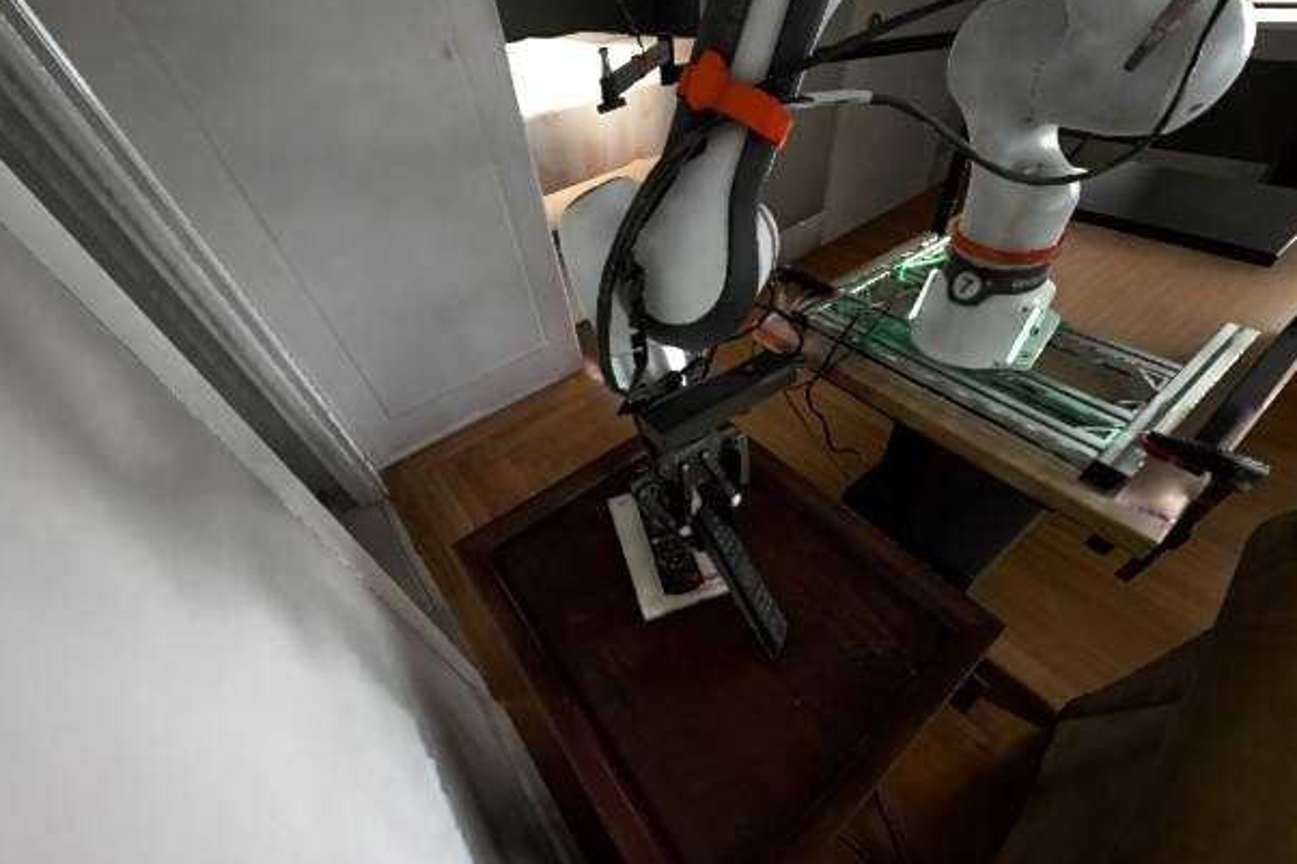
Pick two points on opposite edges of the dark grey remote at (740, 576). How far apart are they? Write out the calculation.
True size ≈ 17.4 cm
Opposite edges: (699, 506), (782, 647)
Size in pixels = sqrt((782 - 699)^2 + (647 - 506)^2) = 164 px
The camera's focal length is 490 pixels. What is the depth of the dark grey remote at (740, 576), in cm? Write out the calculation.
Distance = focal length * true size / size in pixels = 490 * 17.4 / 164 = 52.0 cm
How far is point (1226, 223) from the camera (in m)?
0.963
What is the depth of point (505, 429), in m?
1.821
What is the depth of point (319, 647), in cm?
41.7
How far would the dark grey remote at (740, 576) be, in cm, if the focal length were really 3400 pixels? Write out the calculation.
Distance = focal length * true size / size in pixels = 3400 * 17.4 / 164 = 360.7 cm
